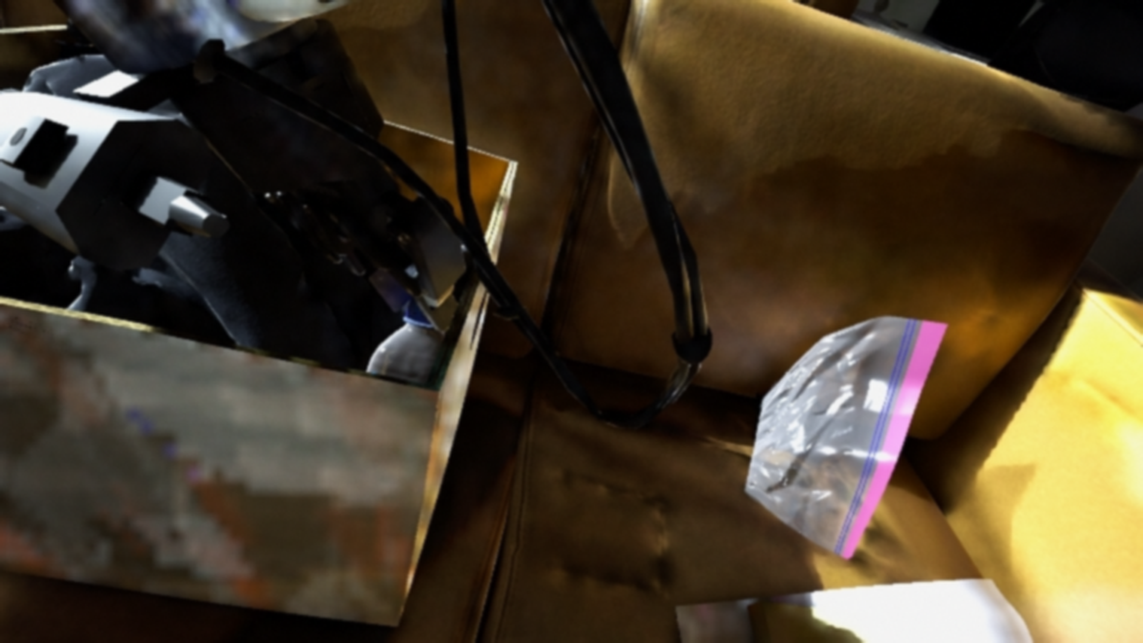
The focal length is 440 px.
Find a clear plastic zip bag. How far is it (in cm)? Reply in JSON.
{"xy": [834, 413], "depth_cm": 47.9}
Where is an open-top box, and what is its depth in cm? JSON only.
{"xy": [197, 459], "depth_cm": 21.7}
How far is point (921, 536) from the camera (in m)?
0.513
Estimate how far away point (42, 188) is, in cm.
11.7
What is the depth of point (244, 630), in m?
0.313
